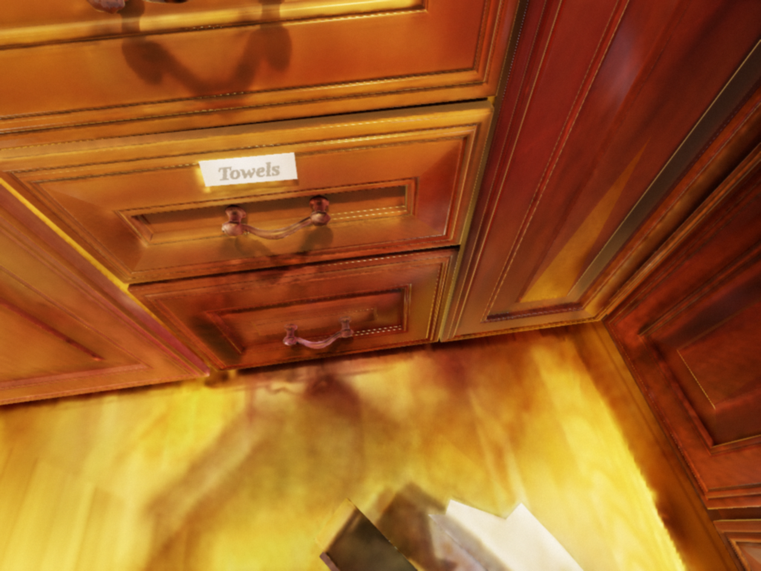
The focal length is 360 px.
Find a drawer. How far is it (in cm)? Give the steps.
Location: (375, 172)
Edges: (47, 218), (477, 175)
Size in the image = √((477 - 47)² + (218 - 175)²) = 432 px
Real size ≈ 36.6 cm
Distance from the camera = focal length × real size / size in the image = 360 × 36.6 / 432 = 30.5 cm
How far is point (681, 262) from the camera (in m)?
0.453
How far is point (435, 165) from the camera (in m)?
0.301
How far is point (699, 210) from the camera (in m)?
0.397
